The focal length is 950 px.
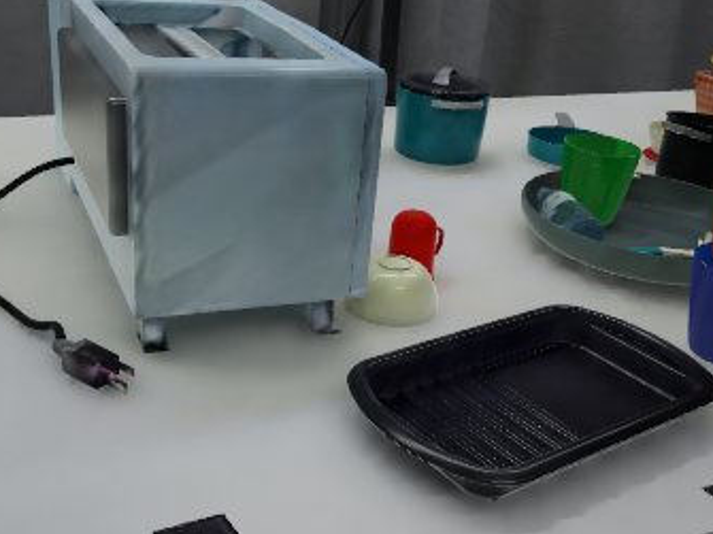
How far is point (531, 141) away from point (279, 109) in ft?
2.07

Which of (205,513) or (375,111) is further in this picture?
(375,111)

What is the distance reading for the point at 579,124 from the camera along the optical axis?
1384 millimetres

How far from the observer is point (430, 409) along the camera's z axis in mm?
637

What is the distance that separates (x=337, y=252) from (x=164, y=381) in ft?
0.51

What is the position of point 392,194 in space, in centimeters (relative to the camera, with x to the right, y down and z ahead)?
(3.9, -7.8, 103.3)

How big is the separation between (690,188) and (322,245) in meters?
0.52

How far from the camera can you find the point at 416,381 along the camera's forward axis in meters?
0.66

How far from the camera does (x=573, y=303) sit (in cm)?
81.9

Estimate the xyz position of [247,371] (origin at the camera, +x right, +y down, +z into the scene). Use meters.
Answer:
(-0.076, 0.073, 0.665)

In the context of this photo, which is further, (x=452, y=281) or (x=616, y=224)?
(x=616, y=224)

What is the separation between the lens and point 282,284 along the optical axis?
2.259 feet

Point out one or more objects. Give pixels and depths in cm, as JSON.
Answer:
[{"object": "light blue toaster oven", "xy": [173, 103], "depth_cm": 60.2}, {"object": "black lid", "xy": [465, 84], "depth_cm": 113.1}, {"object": "upturned cream bowl", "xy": [407, 294], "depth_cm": 74.7}, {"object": "black tray", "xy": [597, 373], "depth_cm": 70.4}]

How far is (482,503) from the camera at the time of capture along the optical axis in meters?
0.55

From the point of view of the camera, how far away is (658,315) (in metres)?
0.81

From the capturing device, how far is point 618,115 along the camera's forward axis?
145.2 cm

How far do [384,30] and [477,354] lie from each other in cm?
78.1

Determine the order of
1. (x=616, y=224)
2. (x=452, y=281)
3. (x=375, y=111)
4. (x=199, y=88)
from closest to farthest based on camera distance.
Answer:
(x=199, y=88) → (x=375, y=111) → (x=452, y=281) → (x=616, y=224)
